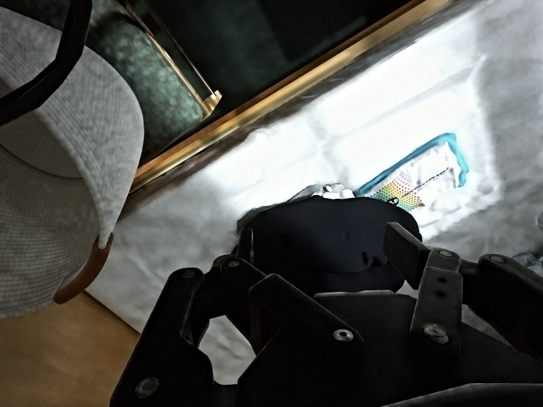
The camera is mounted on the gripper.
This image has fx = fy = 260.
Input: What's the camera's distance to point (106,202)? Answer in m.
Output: Maybe 0.296 m.
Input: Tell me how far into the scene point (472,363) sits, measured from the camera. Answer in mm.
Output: Estimated at 66 mm.
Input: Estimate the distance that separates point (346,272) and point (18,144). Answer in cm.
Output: Around 81.3 cm, point to point.
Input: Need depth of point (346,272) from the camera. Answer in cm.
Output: I'd estimate 65.9 cm.
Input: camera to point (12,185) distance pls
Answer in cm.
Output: 53.6 cm, roughly.
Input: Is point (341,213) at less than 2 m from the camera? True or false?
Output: True
